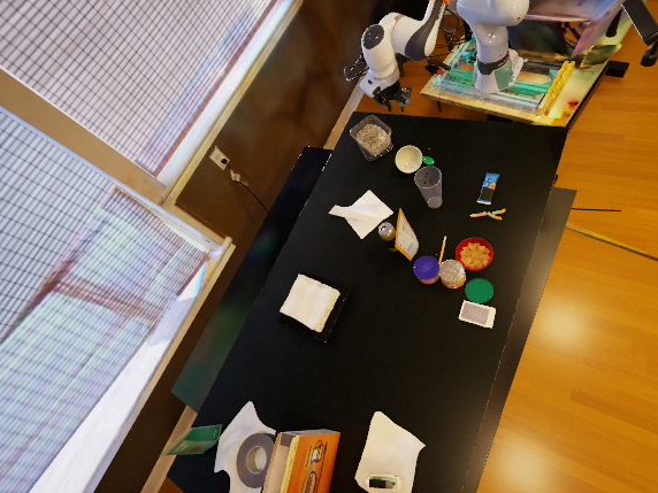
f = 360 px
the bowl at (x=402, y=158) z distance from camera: 1.52 meters
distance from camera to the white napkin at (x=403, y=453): 1.09 meters
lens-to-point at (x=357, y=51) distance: 2.73 meters
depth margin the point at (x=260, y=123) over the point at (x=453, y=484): 1.11 meters
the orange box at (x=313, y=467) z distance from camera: 1.03 meters
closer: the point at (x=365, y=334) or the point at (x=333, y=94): the point at (x=365, y=334)
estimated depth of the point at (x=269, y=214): 2.14 meters
